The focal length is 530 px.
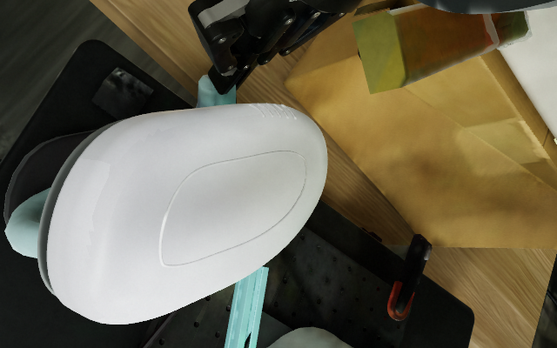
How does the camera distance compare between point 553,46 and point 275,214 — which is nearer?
point 275,214

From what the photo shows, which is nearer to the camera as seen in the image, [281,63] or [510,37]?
[510,37]

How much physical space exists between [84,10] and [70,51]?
111mm

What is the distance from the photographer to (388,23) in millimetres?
228

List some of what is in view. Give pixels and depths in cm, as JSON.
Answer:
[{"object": "dark square", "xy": [118, 86], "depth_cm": 46.9}, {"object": "white rounded shell", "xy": [150, 257], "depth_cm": 26.2}]

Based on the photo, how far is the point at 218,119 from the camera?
290mm

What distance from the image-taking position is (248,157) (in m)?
0.296

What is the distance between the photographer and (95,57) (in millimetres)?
463

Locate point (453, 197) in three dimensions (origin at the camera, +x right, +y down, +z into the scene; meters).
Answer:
(0.232, 0.032, 0.706)

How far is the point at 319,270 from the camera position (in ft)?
1.893

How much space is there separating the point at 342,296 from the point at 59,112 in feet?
1.144

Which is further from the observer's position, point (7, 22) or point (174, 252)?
point (7, 22)

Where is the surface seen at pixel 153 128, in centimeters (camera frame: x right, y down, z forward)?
(-6.3, -2.3, 26.9)

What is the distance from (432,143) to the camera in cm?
64.2

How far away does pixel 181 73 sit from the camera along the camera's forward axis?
0.616 metres

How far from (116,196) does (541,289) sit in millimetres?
1001

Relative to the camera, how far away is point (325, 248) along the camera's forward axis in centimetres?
58.4

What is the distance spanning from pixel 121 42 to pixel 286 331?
998 mm
